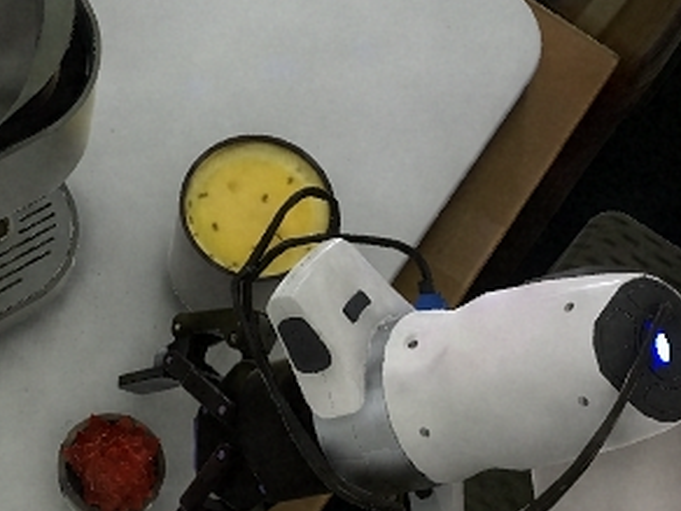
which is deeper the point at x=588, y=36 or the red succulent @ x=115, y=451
The point at x=588, y=36.

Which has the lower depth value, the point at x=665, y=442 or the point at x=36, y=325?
The point at x=665, y=442.

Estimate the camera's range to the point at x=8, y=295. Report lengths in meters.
Around 1.24 m.

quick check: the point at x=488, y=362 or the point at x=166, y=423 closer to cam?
The point at x=488, y=362.

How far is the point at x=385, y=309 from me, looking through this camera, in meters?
Around 1.08 m.

